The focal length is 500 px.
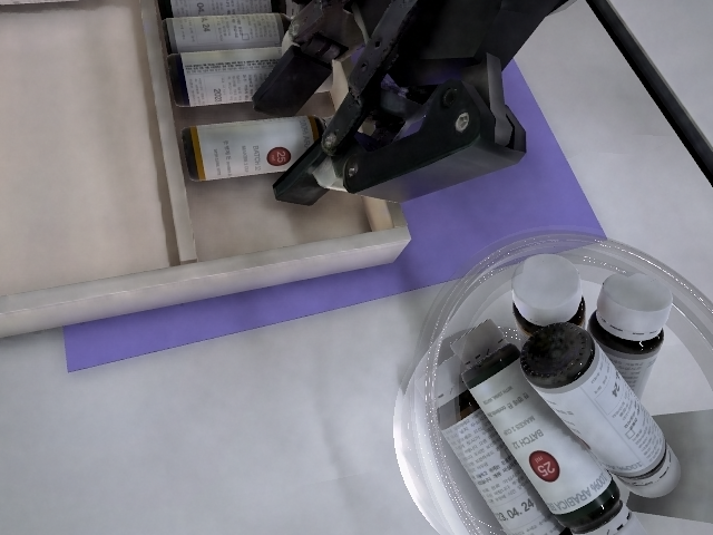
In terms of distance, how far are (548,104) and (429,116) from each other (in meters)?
0.181

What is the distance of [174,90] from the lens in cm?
23.2

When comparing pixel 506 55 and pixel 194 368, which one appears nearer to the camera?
pixel 506 55

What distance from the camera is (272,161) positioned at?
0.743 ft

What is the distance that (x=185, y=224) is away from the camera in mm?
198

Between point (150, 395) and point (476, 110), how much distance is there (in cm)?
15.8

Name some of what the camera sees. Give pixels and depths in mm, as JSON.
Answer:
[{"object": "bottle", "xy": [207, 155], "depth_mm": 216}]

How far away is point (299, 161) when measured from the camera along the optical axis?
0.679 feet

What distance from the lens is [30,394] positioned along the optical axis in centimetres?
18.9

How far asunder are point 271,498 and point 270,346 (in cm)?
5.9

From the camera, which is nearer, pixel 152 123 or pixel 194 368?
pixel 194 368

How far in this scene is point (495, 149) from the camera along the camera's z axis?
0.148 meters

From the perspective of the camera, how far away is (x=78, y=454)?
18.4cm

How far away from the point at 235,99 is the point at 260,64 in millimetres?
21

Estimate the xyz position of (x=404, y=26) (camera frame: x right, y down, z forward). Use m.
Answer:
(0.015, -0.077, 0.159)

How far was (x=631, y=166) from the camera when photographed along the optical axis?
0.292 m

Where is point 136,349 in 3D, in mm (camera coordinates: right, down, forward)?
(-88, 33, 200)

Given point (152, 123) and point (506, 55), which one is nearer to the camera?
point (506, 55)
